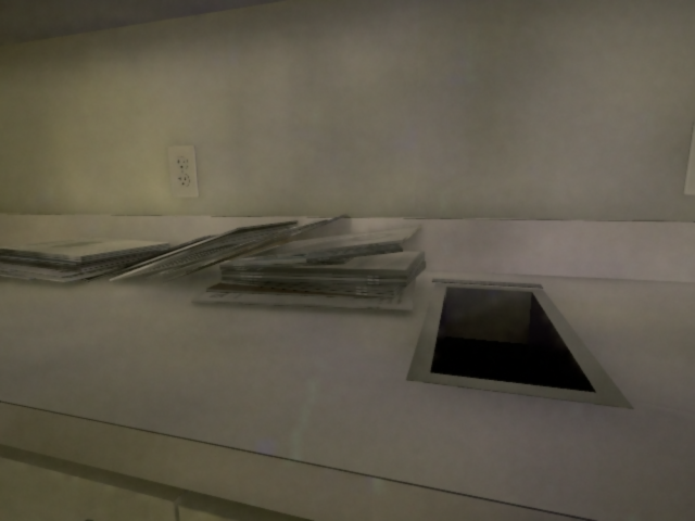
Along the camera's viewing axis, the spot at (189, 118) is 88 cm out.
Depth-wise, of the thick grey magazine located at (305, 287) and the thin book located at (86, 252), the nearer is the thick grey magazine.
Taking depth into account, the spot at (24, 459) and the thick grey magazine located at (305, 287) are 35 cm apart.
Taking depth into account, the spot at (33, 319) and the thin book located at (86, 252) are 27 cm apart.
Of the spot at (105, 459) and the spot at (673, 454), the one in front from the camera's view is the spot at (673, 454).
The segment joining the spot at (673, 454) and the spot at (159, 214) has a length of 100 cm.
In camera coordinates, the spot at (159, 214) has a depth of 95 cm.
